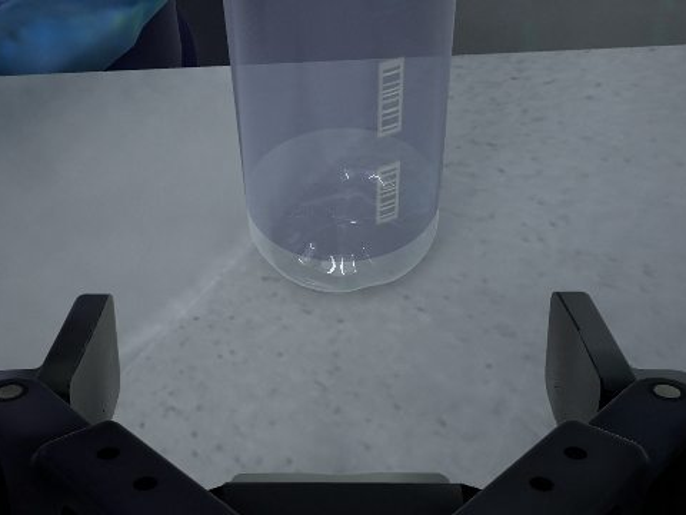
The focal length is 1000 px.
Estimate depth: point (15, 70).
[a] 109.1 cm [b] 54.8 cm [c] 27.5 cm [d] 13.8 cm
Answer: [b]
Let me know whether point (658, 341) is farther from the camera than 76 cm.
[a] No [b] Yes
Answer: [a]
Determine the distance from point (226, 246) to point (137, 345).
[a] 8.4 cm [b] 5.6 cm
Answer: [b]
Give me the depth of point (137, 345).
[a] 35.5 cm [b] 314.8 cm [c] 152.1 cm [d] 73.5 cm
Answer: [a]
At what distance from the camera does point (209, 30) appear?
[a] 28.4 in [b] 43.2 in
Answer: [b]
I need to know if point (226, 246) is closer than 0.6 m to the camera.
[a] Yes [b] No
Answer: [a]
